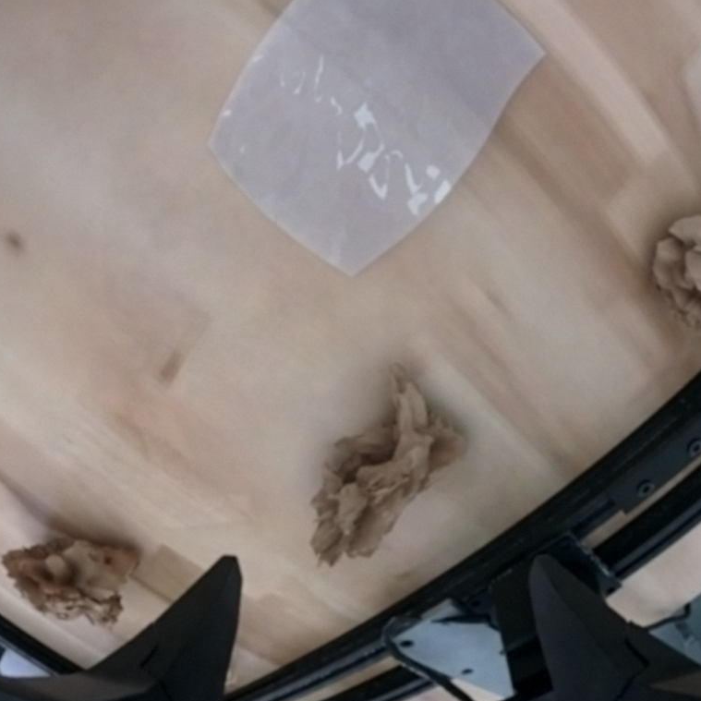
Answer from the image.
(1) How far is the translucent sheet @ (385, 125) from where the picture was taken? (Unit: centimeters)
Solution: Depth: 14.4cm.
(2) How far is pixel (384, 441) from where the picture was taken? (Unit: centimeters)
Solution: Depth: 19.5cm.
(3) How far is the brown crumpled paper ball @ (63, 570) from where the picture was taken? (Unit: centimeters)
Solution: Depth: 19.7cm.
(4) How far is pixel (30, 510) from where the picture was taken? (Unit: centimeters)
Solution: Depth: 23.0cm.
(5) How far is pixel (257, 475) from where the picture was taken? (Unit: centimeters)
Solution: Depth: 21.0cm.
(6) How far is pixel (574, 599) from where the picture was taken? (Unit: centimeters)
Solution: Depth: 9.0cm.
